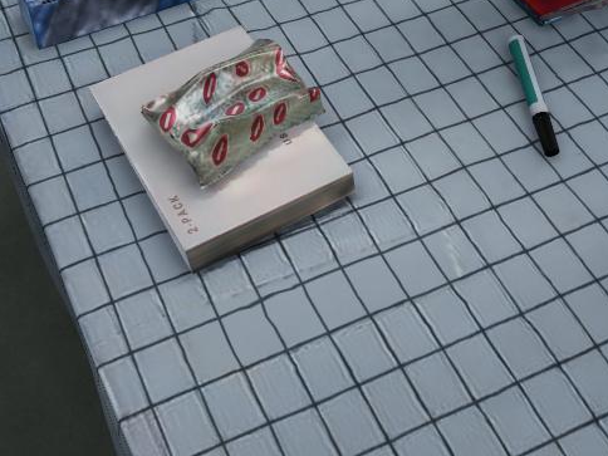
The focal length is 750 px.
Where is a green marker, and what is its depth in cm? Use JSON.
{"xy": [535, 103], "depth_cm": 72.9}
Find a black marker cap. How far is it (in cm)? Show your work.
Pixel: (549, 145)
Endpoints: (538, 112), (553, 157)
Span in pixels = sqrt((553 - 538)^2 + (157 - 112)^2) = 47 px
Physical span: about 4.6 cm
Depth = focal length * physical span / span in pixels = 750 * 4.6 / 47 = 73.4 cm
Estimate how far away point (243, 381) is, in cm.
59.5
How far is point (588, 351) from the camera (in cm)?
60.6
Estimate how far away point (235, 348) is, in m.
0.61
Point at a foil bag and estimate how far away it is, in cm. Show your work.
Pixel: (217, 109)
Endpoints: (208, 66), (259, 147)
Span in pixels = sqrt((259 - 208)^2 + (147 - 66)^2) = 96 px
Physical span: about 8.6 cm
Depth = focal length * physical span / span in pixels = 750 * 8.6 / 96 = 67.2 cm
